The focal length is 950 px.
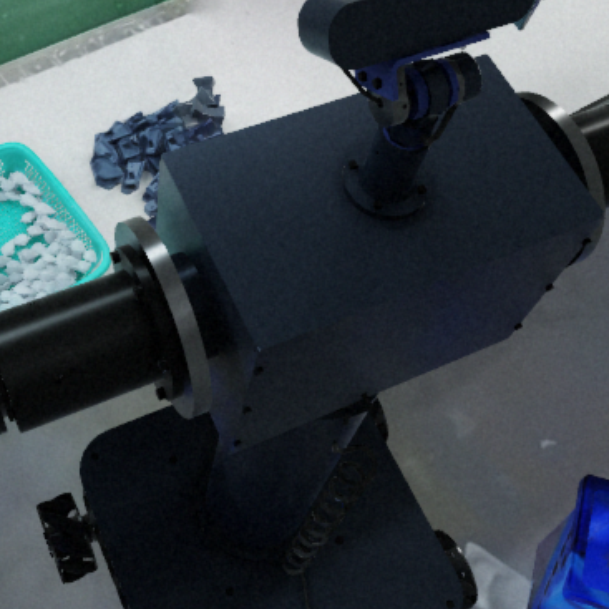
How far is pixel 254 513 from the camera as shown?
130.2 centimetres

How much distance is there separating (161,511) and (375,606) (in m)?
0.353

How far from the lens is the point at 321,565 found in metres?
1.484

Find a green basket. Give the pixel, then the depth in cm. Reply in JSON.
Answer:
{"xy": [9, 153], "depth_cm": 111.7}

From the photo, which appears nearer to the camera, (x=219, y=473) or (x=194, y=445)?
(x=219, y=473)

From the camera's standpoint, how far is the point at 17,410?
0.683 m

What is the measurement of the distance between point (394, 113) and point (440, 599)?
1.054 m

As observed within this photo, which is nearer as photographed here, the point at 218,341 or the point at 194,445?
the point at 218,341

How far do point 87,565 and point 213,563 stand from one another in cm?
25.9

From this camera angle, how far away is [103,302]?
708 mm

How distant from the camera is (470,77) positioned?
63.3 centimetres

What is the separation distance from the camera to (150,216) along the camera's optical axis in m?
1.158

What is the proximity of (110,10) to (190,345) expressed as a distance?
788 millimetres

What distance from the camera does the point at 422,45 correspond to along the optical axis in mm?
599

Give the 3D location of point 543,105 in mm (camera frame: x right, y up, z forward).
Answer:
(205, 172, 824)

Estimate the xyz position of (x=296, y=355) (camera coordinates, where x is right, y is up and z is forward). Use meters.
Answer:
(-0.006, -0.038, 0.703)

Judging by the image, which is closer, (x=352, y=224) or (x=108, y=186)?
(x=352, y=224)

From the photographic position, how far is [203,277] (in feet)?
2.381
